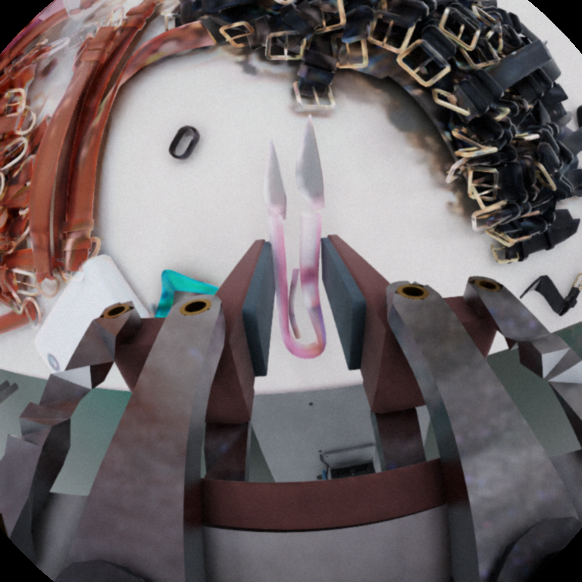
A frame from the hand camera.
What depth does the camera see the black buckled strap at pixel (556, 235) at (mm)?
155mm
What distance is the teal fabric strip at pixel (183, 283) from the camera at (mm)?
157mm
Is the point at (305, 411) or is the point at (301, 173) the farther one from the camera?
the point at (305, 411)
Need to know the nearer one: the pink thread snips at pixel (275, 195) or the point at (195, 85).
the pink thread snips at pixel (275, 195)
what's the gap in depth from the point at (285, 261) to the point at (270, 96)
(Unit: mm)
37mm
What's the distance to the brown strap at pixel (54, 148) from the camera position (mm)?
112mm
